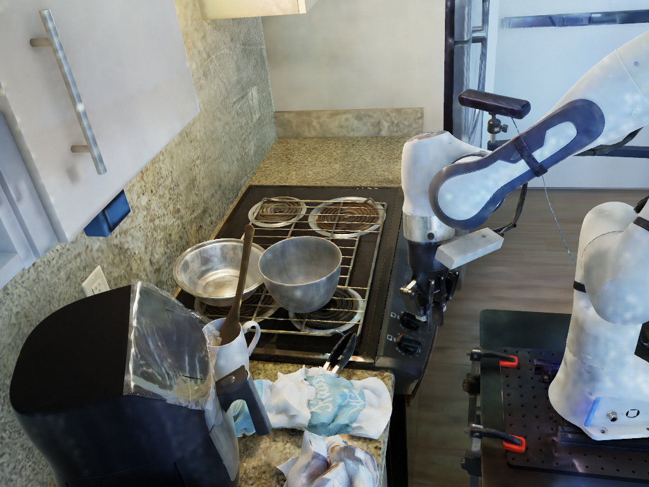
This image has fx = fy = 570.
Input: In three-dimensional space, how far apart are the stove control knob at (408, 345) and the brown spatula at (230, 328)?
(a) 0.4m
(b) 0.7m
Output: a
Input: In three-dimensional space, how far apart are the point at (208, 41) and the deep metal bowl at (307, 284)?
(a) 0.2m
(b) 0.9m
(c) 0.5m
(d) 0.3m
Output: b
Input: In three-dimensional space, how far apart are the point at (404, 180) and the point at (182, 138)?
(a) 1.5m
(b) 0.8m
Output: b
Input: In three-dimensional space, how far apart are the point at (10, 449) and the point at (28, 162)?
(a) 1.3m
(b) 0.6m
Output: b
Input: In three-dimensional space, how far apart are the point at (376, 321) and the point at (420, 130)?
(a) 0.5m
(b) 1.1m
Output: b
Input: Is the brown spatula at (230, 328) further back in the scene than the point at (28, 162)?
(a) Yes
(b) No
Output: a
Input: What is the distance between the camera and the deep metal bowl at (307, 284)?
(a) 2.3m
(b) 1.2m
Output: b
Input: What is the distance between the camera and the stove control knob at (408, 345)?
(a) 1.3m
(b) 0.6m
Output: a
